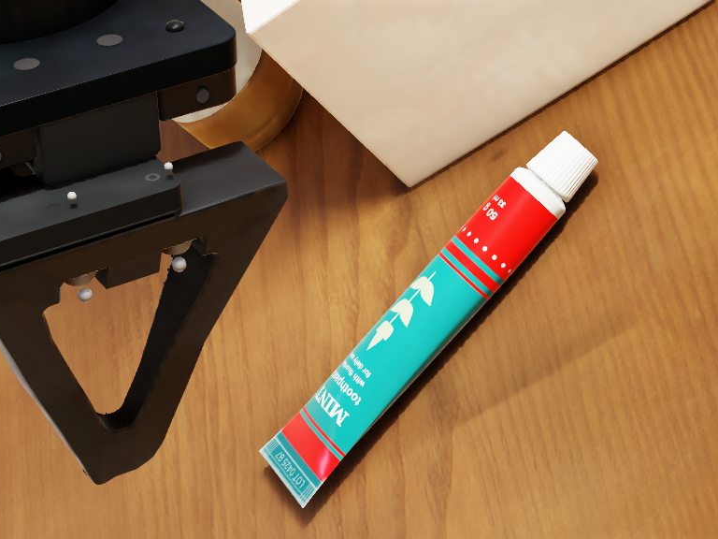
viewer distance to the surface at 294,202: 83 cm
camera range to the surface at 235,10: 84 cm
the surface at 309,254 depth value: 81 cm
